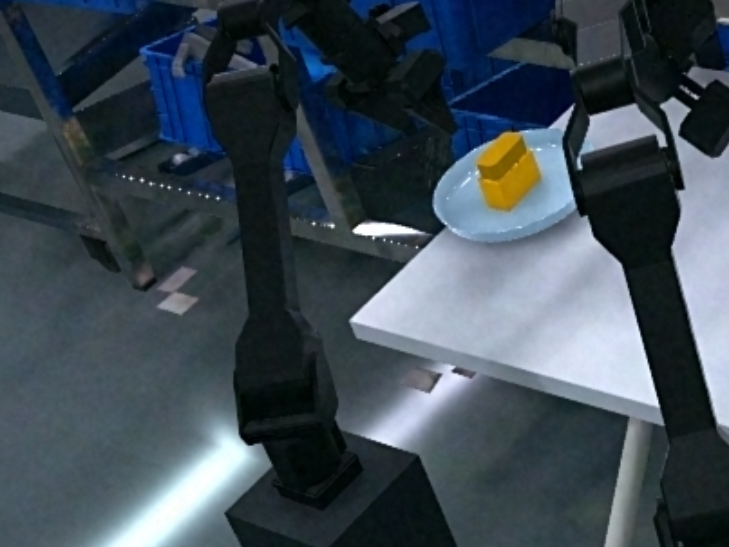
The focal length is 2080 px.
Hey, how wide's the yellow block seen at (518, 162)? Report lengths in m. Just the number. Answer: 0.07
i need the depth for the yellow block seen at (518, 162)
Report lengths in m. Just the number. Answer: 2.22
